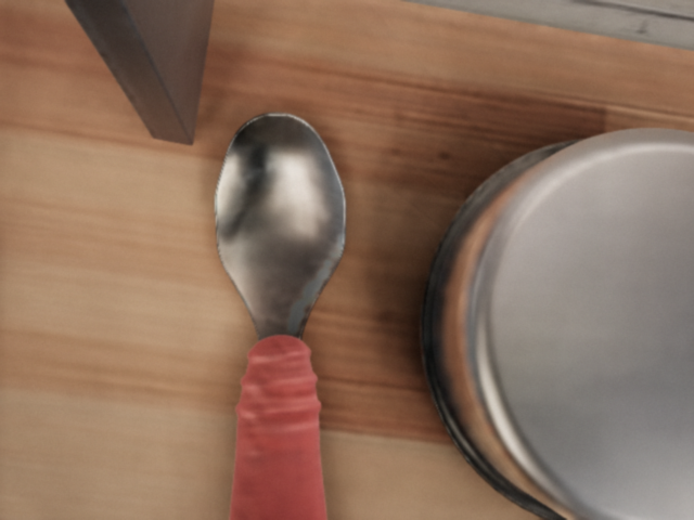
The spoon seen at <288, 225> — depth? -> The depth is 159 mm.
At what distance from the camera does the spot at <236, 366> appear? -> The camera is 157 mm from the spot at <236, 366>.
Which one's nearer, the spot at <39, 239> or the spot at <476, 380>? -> The spot at <476, 380>, I think.
